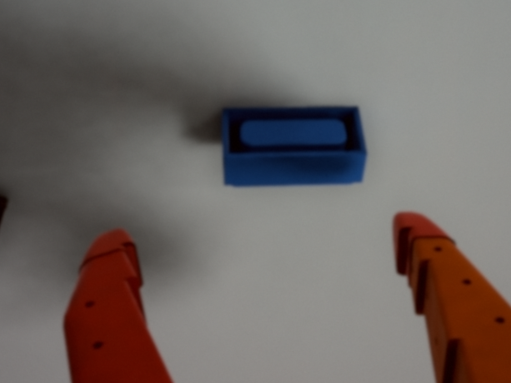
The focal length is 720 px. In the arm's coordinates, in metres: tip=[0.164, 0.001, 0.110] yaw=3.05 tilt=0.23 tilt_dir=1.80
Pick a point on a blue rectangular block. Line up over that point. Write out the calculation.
Blue rectangular block: at (281, 161)
Spot straight below the gripper: (321, 166)
Offset right in the picture ≈ -0.009 m
Offset up in the picture ≈ 0.002 m
Picture right, in the arm's axes = (cos(yaw), sin(yaw)) = (cos(3.05), sin(3.05)) = (-0.996, 0.091)
Picture up, in the arm's axes = (-sin(yaw), cos(yaw)) = (-0.091, -0.996)
Move = offset right × picture right + offset up × picture up = -0.009 × (-0.996, 0.091) + 0.002 × (-0.091, -0.996) = (0.009, -0.003) m
Goal = tip + move = (0.164, 0.001) + (0.009, -0.003) = (0.173, -0.002) m
Length of the move = √(0.009² + (-0.003)²) = 0.009 m
Lined up before the move (within 0.02 m)? 0.009 < 0.02, so yes
